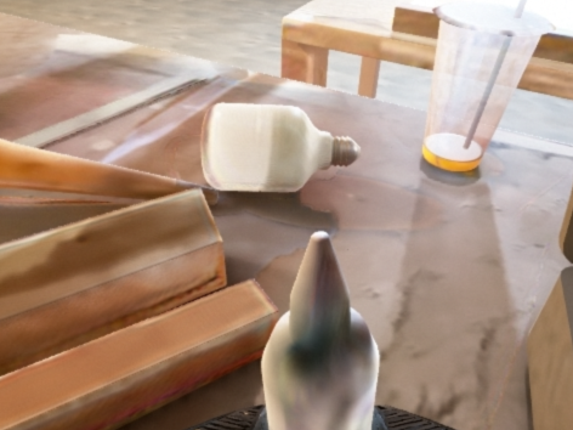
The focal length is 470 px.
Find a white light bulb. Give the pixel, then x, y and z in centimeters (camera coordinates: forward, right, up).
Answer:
[254,142], at (37.3, -2.5, 5.7)

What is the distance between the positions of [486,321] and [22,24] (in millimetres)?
825

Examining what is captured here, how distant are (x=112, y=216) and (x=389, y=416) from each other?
0.221 m

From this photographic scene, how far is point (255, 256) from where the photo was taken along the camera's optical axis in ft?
1.163

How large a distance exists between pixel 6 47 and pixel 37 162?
1.398ft

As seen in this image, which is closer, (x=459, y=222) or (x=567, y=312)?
(x=567, y=312)

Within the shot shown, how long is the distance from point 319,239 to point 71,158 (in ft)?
1.121

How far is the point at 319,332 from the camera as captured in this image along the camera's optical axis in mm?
110

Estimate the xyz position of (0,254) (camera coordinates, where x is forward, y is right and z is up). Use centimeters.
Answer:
(27.3, -16.0, -2.2)

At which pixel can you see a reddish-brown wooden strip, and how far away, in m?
(100, 383), 0.221 m

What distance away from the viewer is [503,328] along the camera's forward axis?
11.87 inches

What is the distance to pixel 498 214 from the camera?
0.404 meters

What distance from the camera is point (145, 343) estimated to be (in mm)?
240

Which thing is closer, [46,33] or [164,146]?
[164,146]

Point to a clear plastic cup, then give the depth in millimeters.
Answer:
(464, 67), 394 millimeters

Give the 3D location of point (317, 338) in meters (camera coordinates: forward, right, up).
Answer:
(0.111, 0.008, -0.029)

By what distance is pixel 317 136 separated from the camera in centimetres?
39.4

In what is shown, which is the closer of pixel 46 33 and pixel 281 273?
pixel 281 273

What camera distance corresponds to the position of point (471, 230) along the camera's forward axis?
38.5 cm

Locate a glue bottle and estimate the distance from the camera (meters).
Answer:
[325,429], 0.119 meters

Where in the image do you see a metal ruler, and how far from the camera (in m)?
(41,140), 0.483 m

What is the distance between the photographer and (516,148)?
502 millimetres
